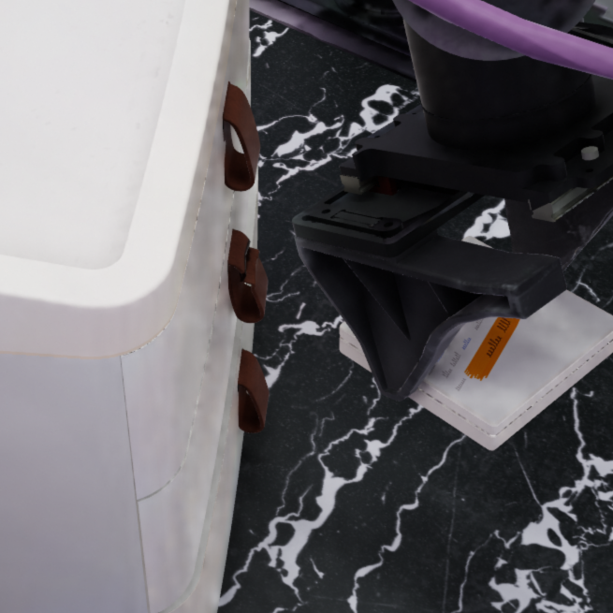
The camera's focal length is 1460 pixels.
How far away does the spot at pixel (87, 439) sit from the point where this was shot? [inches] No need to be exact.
~18 in

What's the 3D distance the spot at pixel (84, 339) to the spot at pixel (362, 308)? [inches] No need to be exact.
~5 in

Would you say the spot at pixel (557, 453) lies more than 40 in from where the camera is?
nope

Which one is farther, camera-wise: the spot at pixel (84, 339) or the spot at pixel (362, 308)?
the spot at pixel (362, 308)

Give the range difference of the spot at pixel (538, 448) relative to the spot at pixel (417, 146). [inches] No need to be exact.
~8 in

